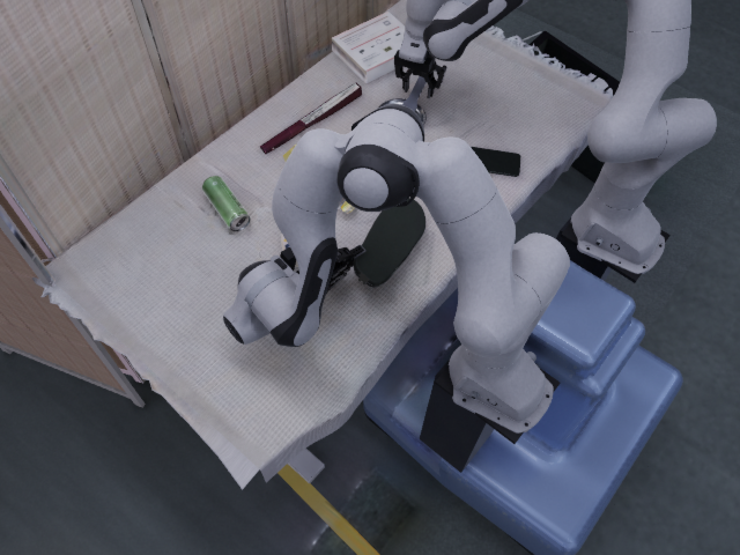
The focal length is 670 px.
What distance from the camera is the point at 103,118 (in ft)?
4.970

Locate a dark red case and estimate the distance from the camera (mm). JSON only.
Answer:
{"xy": [337, 104], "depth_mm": 1794}

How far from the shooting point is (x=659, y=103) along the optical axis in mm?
1306

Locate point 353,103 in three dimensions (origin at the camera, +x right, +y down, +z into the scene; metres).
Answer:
(-0.046, -0.478, 1.828)

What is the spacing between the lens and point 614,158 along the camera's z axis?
1310mm

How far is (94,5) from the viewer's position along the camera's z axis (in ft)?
4.441

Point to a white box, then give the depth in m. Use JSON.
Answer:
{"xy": [369, 46], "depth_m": 1.883}

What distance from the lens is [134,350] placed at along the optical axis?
143.4cm

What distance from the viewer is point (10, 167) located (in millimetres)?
1335

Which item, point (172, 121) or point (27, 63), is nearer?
point (27, 63)

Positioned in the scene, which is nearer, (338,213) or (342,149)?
(342,149)

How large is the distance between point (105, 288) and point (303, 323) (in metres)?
0.569

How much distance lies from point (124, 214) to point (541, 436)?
1.205m

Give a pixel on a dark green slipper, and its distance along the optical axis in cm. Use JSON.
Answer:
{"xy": [383, 249], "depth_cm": 149.3}

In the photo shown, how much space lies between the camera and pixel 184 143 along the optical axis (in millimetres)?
1845

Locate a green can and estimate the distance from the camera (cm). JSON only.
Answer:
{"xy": [238, 223], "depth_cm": 158.0}

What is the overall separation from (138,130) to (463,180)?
3.261 ft

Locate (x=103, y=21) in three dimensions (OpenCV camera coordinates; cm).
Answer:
(-55.8, -53.6, 139.4)

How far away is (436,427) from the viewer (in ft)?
5.362

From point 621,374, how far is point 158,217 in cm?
133.1

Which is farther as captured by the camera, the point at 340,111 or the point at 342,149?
the point at 340,111
